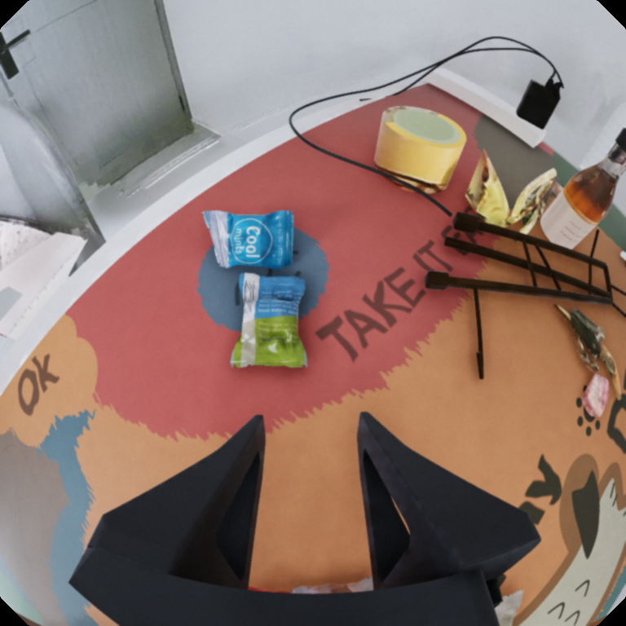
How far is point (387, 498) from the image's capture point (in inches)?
3.24

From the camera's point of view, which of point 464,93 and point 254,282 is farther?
point 464,93

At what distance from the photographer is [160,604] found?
2.4cm

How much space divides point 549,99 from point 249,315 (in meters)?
0.471

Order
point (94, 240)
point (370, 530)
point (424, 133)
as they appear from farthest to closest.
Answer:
1. point (94, 240)
2. point (424, 133)
3. point (370, 530)

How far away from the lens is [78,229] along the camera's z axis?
0.500 meters

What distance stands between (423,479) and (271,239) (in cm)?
16.5

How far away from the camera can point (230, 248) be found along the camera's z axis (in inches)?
7.37

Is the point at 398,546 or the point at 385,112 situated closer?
the point at 398,546

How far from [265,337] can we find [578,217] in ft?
0.936

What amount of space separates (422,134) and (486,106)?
0.715 ft

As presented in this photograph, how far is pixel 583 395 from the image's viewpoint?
0.503 ft

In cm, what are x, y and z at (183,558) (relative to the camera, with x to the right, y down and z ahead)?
(-2.2, 4.2, 3.4)

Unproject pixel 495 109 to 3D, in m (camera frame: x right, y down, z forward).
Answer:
(0.270, -0.300, 0.296)

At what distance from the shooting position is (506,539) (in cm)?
3.0

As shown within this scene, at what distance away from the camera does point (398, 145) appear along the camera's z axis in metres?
0.198

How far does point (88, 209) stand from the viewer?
510 mm
